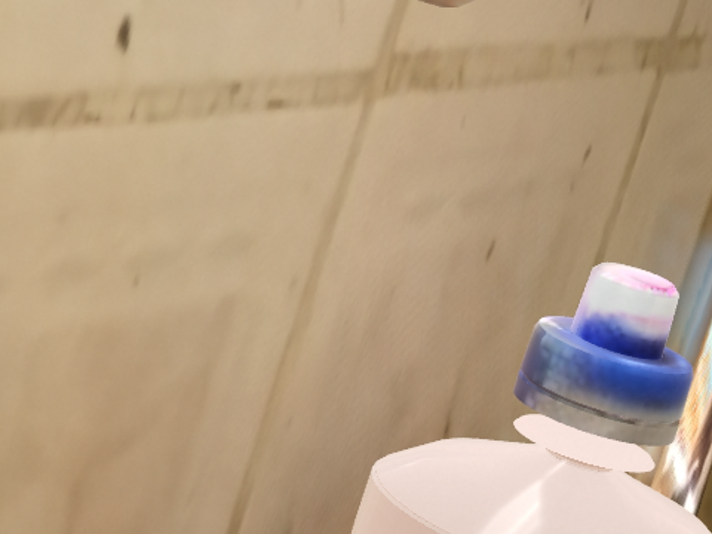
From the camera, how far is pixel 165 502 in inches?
32.16

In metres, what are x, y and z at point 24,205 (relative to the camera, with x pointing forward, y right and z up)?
(0.683, -0.064, 0.012)

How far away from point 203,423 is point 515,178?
0.628ft

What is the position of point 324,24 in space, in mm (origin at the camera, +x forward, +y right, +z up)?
(801, -7, 54)

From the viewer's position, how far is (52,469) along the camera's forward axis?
74.6 cm

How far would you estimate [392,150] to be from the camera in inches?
34.54

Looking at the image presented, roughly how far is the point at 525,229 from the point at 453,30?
13.7 centimetres

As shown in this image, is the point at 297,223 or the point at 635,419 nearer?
the point at 635,419

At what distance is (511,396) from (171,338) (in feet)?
0.97

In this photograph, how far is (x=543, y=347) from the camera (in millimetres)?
547

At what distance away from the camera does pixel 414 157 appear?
2.939ft

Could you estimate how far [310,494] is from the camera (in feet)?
3.01

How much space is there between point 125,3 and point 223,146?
8.2 centimetres

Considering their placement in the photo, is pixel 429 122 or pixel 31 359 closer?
pixel 31 359

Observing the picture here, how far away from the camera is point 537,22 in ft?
3.12

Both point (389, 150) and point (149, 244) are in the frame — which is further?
point (389, 150)

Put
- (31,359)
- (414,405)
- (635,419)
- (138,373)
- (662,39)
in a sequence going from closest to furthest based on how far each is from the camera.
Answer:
(635,419) → (31,359) → (138,373) → (414,405) → (662,39)

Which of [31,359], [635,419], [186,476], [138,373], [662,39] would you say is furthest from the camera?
[662,39]

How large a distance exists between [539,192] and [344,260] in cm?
15.0

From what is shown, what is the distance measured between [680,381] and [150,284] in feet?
0.77

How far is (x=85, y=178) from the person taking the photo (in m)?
0.71

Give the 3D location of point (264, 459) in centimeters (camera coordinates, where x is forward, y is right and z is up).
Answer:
(87.2, -2.2, -4.7)

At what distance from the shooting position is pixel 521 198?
1.00 meters
